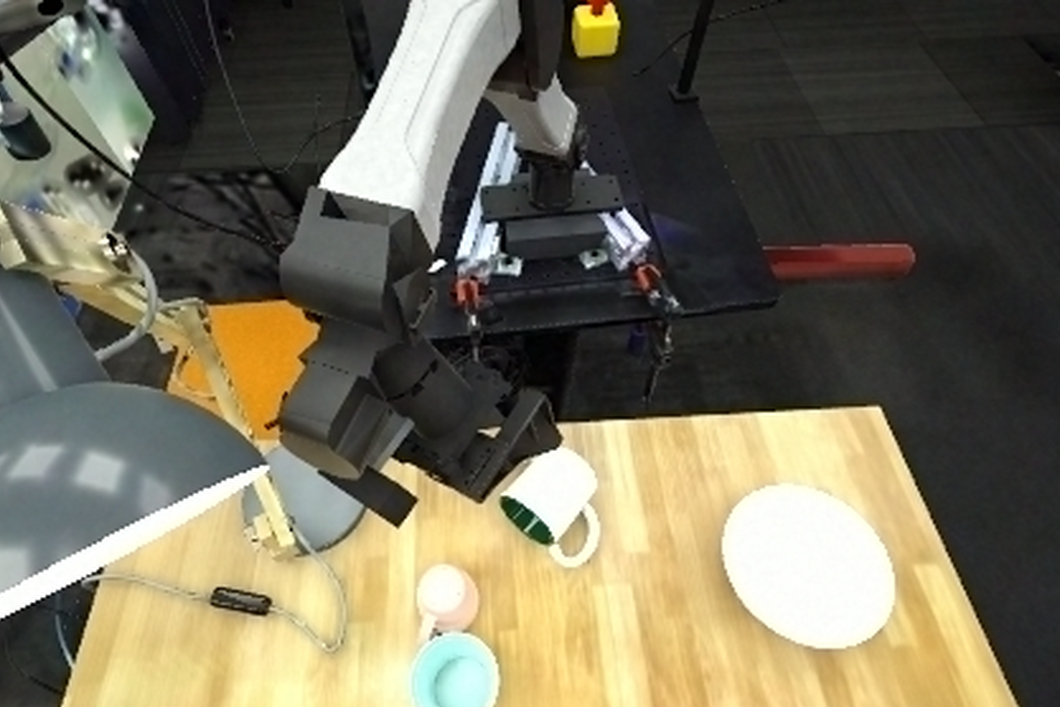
Query: The white mug: how wide? Use inches. Round it.
Result: 4 inches
